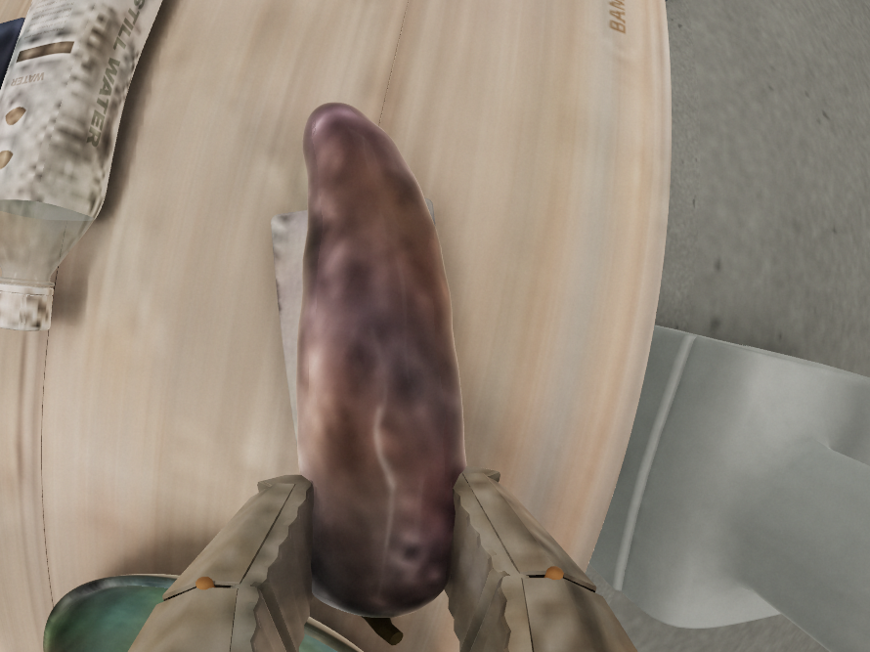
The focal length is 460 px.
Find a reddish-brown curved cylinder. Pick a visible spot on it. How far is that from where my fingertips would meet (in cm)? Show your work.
Where the fingertips would meet: at (379, 494), depth: about 11.7 cm
Reddish-brown curved cylinder: at (372, 562), depth: about 9.0 cm
Forward = object depth - fingertip depth = 9.0 - 11.7 = -2.7 cm
Right of the fingertips: about -0.1 cm
Down from the fingertips: about 0.6 cm
Total distance = sqrt(forward^2 + right^2 + down^2) = sqrt((-2.7)^2 + (-0.1)^2 + 0.6^2) = 2.8 cm
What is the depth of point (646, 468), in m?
0.493
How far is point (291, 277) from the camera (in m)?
0.170
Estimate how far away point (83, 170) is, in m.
0.164
